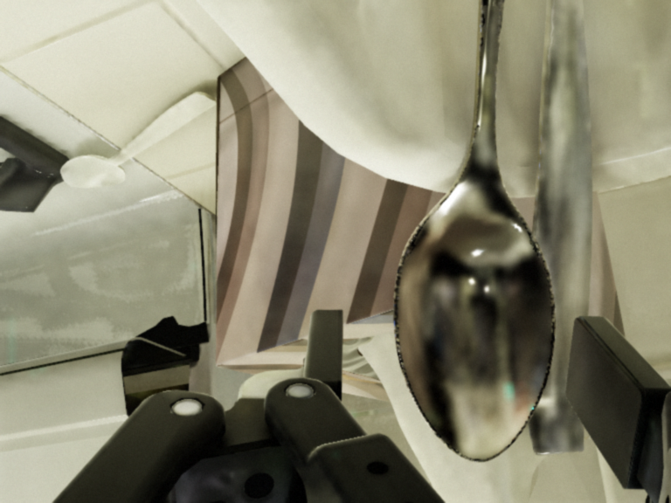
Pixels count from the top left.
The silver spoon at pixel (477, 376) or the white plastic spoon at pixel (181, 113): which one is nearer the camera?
silver spoon
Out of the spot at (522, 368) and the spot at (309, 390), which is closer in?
spot at (309, 390)
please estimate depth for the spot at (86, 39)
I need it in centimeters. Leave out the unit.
28.3
